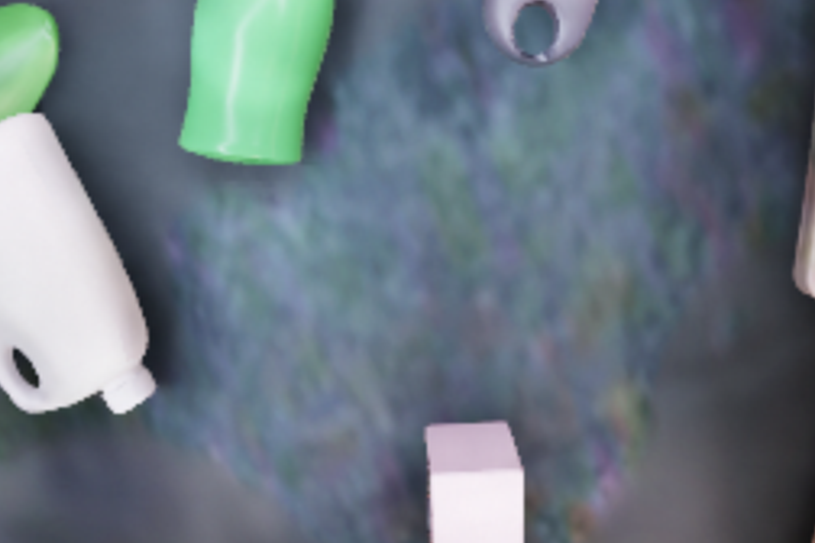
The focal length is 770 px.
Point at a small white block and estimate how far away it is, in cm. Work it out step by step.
Pixel: (477, 496)
Opposite edges: (427, 521), (523, 521)
Span in the image = 523 − 427 = 96 px
Actual span ≈ 2.0 cm
Depth = focal length × actual span ÷ span in the image = 770 × 2.0 ÷ 96 = 16.0 cm
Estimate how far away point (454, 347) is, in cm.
17.8
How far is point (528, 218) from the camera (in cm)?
16.9
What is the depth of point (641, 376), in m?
0.18
